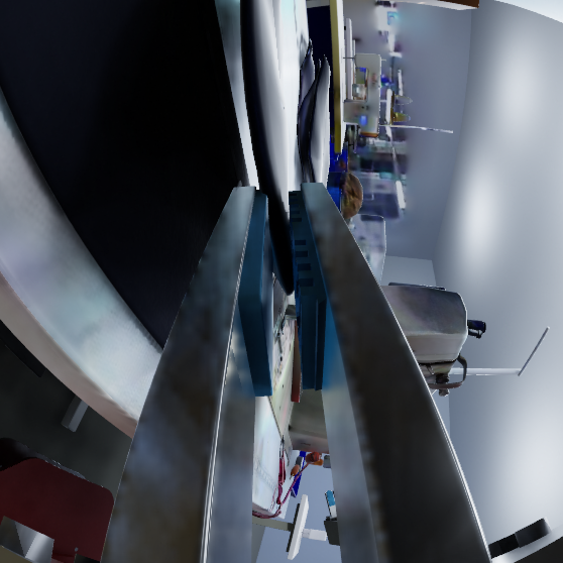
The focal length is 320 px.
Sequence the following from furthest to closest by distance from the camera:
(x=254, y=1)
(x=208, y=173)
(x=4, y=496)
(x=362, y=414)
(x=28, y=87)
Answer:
(x=4, y=496) > (x=208, y=173) > (x=254, y=1) > (x=28, y=87) > (x=362, y=414)

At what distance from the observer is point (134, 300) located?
0.111m

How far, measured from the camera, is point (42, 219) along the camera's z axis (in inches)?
2.78

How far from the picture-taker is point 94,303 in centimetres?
9.5

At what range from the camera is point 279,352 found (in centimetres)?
40.1

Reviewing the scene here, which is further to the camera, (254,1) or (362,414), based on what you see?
(254,1)

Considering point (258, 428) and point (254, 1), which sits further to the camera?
point (258, 428)

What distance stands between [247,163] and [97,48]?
16.1 centimetres

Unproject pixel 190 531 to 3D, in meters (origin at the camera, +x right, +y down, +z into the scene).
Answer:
(-0.006, 0.017, 0.016)

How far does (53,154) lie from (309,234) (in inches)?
2.81

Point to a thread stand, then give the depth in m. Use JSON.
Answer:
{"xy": [516, 372], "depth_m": 0.806}

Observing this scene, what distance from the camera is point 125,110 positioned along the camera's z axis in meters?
0.088

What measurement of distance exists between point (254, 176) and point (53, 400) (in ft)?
3.115

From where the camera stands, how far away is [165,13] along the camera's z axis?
90mm

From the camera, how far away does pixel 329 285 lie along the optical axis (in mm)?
40

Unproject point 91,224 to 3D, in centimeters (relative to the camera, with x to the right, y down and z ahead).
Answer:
(-5.9, -1.8, 8.5)

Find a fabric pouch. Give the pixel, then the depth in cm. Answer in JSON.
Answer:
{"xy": [318, 163], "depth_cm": 41.2}

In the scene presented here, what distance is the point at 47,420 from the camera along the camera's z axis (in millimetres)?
713

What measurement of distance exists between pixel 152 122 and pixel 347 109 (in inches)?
73.26
